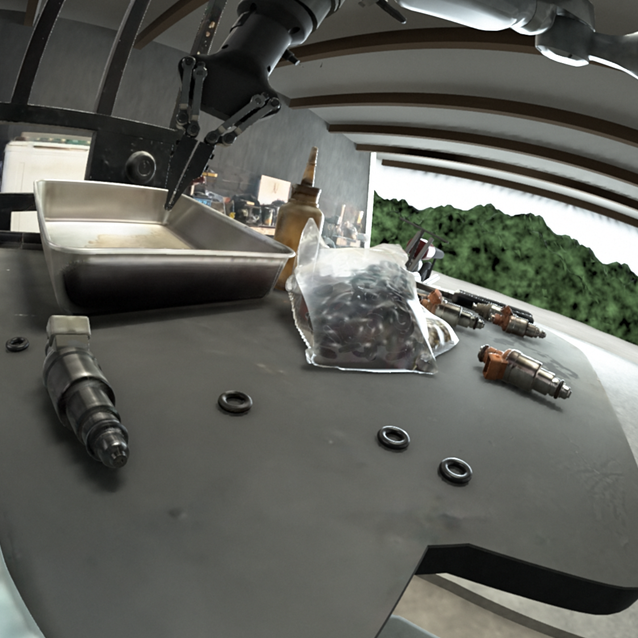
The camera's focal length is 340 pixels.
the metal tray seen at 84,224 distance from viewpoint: 328 mm
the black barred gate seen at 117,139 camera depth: 398 mm
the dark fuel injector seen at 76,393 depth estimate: 88 mm
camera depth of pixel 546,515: 96 mm
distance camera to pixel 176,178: 232 mm
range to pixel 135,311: 202 mm
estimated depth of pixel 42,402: 102 mm
